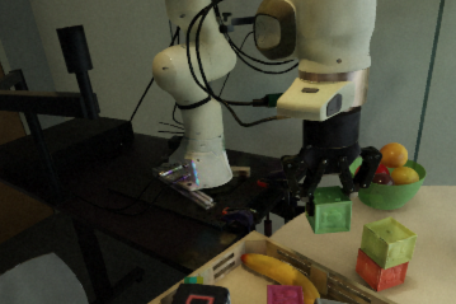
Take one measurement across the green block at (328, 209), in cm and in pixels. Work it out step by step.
Actual size ~ 7.3 cm
Edges: (328, 186), (328, 232)
Size in the image = 232 - 186 = 46 px
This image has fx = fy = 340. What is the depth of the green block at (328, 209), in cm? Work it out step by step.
Distance = focal length * actual size / size in the image = 340 * 7.3 / 46 = 54.0 cm
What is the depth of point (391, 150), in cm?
76.9
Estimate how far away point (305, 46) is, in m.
0.433
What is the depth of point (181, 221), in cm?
91.1
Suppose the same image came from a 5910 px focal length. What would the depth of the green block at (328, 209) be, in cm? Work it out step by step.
Distance = focal length * actual size / size in the image = 5910 * 7.3 / 46 = 937.9 cm
